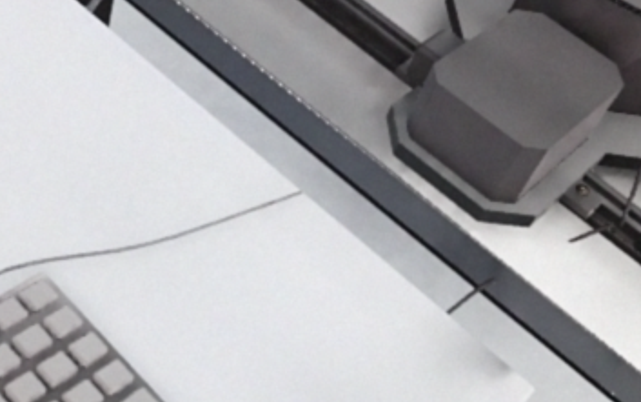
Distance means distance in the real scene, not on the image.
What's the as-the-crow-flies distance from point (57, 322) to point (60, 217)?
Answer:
Approx. 8.1 centimetres.
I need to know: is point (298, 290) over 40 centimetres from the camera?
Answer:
Yep.
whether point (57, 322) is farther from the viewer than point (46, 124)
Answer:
Nope.
